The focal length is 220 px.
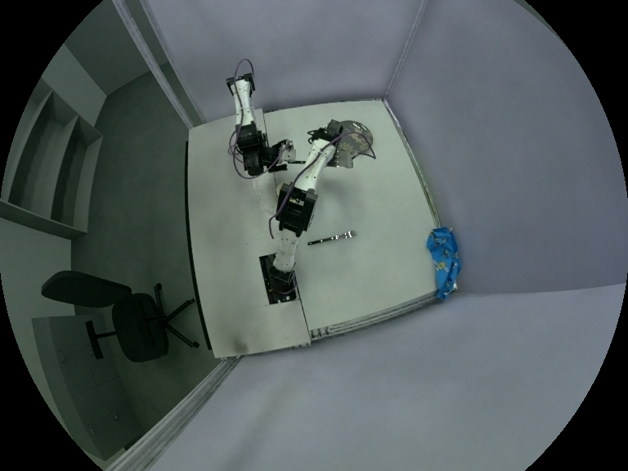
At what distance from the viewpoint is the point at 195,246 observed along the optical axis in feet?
2.861

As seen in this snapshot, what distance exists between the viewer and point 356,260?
35.34 inches

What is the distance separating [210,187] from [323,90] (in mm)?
799

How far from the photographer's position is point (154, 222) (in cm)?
165.2

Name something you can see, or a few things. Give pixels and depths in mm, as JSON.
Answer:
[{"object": "blue patterned cloth", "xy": [450, 262], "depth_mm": 857}]

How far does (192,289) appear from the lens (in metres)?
1.554

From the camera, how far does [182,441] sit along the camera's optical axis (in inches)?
9.53

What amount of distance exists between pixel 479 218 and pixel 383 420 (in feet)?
2.747

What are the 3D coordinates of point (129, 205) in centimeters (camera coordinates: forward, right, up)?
(167.2, -190.7, 30.9)

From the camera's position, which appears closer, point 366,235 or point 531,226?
point 531,226

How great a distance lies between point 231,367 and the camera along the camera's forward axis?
71.9cm

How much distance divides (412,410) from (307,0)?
1248mm

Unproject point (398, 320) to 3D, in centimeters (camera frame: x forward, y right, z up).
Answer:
(88.4, 38.3, -38.7)

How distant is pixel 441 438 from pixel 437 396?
0.117 m

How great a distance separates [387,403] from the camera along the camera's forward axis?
325 mm

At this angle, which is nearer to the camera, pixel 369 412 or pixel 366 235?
pixel 369 412

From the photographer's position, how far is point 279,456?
0.223 meters

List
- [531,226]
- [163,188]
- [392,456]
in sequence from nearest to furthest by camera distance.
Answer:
1. [392,456]
2. [531,226]
3. [163,188]
